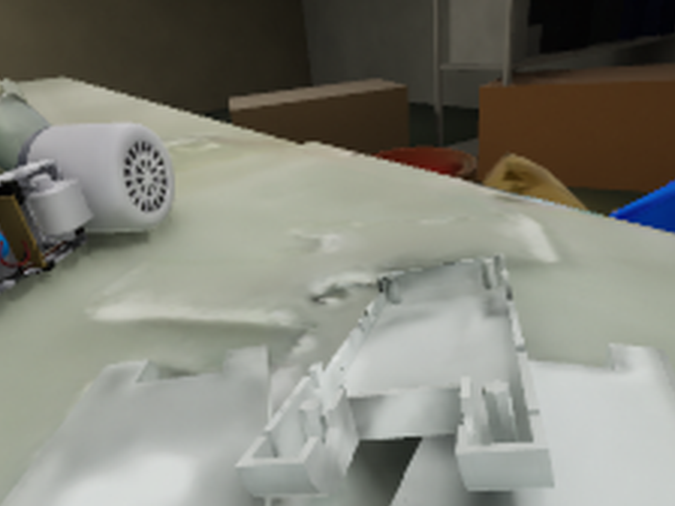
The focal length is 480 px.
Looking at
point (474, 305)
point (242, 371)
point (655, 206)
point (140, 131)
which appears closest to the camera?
point (242, 371)

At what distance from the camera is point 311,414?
0.078 m

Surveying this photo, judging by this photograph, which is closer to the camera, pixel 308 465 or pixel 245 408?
pixel 308 465

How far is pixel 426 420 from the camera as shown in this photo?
79mm

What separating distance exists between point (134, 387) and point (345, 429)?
0.058 meters

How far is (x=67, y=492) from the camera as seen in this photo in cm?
7.6

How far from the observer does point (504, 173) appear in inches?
54.80

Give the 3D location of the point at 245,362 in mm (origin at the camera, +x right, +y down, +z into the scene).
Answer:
(-22, 27, 118)

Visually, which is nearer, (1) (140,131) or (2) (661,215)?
(1) (140,131)

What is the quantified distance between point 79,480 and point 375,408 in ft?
0.165

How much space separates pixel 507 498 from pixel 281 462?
0.103ft

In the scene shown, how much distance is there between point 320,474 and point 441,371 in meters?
0.041

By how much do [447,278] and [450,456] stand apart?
0.087 metres

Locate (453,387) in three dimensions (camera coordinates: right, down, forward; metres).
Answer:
(0.019, 0.022, 0.077)

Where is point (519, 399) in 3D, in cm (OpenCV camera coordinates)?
(3.1, 2.5, 8.1)

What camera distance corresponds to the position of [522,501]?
64 millimetres

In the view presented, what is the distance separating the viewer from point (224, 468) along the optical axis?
79 mm

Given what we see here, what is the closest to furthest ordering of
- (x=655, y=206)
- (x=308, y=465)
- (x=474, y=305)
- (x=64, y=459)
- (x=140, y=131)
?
(x=308, y=465) < (x=64, y=459) < (x=474, y=305) < (x=140, y=131) < (x=655, y=206)

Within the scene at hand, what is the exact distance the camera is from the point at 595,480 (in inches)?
2.62

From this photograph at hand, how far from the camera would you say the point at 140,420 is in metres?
0.096

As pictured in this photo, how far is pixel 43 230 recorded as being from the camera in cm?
22.0

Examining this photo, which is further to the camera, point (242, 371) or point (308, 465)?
point (242, 371)

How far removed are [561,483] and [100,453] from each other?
77 millimetres
